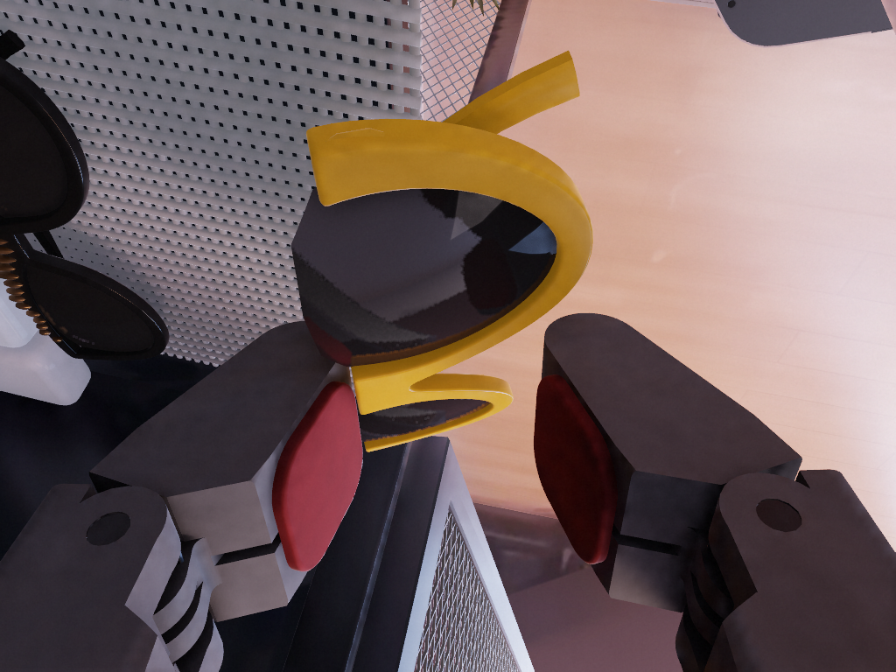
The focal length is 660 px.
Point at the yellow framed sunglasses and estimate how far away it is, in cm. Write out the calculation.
Position in the image: (437, 230)
Edges: (301, 303), (589, 216)
Span in pixels = sqrt((589 - 301)^2 + (303 - 216)^2) = 301 px
Physical span ≈ 4.3 cm
Depth = focal length * physical span / span in pixels = 660 * 4.3 / 301 = 9.4 cm
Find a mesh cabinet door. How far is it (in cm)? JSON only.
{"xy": [391, 622], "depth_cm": 23.6}
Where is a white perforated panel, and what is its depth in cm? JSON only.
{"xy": [395, 57], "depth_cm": 14.8}
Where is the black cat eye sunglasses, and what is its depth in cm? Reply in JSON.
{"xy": [51, 199], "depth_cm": 19.0}
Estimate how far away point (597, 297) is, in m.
2.045
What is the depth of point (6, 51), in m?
0.169
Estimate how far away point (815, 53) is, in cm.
135.5
